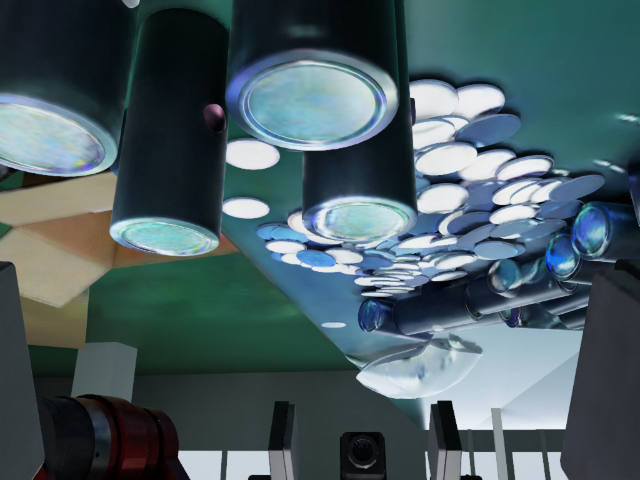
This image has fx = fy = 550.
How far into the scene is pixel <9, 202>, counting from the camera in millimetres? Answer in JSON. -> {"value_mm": 1389}
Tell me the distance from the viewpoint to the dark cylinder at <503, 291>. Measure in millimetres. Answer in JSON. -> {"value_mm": 583}
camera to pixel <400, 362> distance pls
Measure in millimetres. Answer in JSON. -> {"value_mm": 1080}
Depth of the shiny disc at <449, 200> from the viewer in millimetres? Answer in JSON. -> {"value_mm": 428}
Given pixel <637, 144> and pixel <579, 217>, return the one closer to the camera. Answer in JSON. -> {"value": "pixel <637, 144>"}
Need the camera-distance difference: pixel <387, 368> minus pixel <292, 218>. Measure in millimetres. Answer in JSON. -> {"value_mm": 632}
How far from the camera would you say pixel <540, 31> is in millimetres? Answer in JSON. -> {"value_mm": 277}
